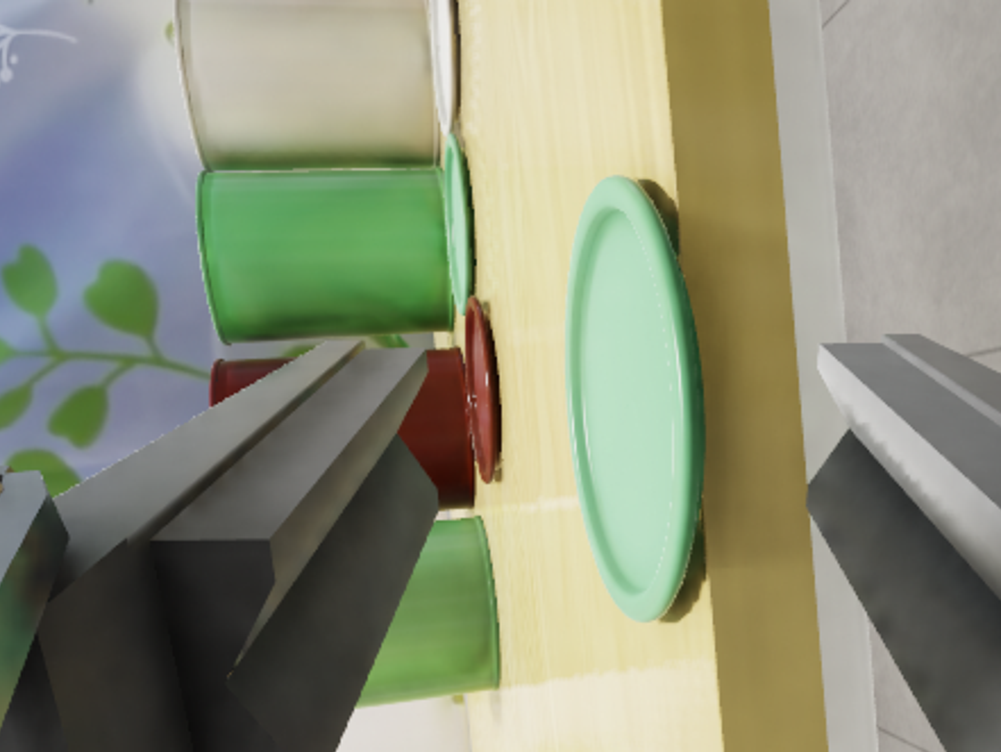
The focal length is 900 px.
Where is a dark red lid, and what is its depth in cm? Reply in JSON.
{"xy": [491, 448], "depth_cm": 39.0}
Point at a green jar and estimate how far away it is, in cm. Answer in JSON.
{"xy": [330, 244], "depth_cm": 51.2}
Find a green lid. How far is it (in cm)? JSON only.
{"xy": [629, 485], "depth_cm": 18.6}
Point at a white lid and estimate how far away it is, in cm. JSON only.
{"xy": [448, 7], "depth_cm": 39.8}
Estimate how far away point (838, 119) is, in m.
1.50
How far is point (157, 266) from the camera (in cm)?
69.1
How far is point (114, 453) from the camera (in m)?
0.68
